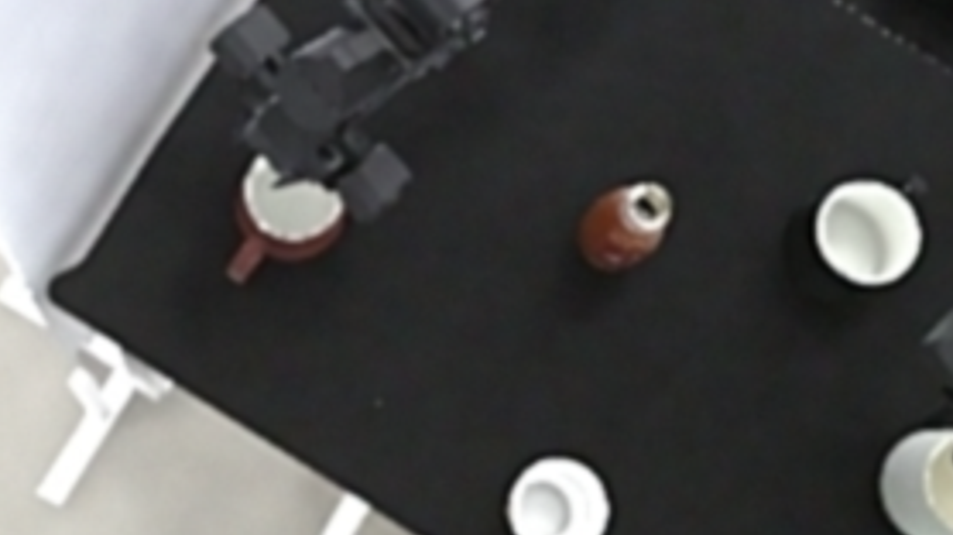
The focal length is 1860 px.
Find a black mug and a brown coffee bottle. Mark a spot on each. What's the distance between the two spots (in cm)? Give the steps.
Black mug: at (879, 245), depth: about 161.2 cm
Brown coffee bottle: at (639, 224), depth: about 146.4 cm
Difference in the image plane: about 23.6 cm
Depth difference = 161.2 - 146.4 = 14.8 cm
Distance = sqrt(difference in the image plane^2 + depth difference^2) = sqrt(23.6^2 + 14.8^2) = 27.9 cm
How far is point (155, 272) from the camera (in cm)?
158.2
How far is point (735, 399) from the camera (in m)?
1.585
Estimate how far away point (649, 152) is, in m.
1.628
